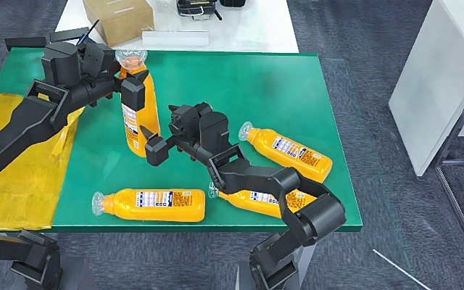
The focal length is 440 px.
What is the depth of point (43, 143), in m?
1.39
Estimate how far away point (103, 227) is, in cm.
121.3
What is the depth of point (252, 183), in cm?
79.7
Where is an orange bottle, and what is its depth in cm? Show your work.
Position in the image: (156, 206)
Edge pixels: (103, 204), (204, 205)
Size in the image = √((204 - 103)² + (205 - 204)²) = 101 px
Physical size ≈ 27.1 cm
Distance = focal length × physical size / size in the image = 440 × 27.1 / 101 = 118.1 cm
